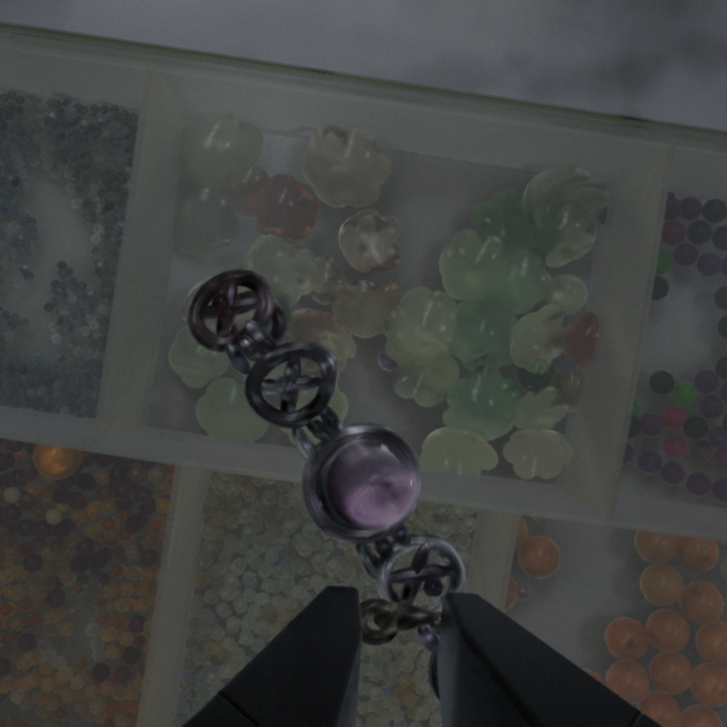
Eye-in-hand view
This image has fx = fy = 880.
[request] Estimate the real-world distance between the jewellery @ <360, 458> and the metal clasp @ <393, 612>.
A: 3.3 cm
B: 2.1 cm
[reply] A: 3.3 cm
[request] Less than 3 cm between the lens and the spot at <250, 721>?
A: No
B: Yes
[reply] A: No
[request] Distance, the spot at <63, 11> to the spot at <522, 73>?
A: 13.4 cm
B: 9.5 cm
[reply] B: 9.5 cm
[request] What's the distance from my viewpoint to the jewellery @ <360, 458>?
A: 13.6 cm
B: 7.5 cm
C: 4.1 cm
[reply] A: 13.6 cm
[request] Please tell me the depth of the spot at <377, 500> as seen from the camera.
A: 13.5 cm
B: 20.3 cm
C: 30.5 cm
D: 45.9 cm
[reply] A: 13.5 cm
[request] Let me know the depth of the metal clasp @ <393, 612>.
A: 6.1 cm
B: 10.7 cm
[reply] B: 10.7 cm
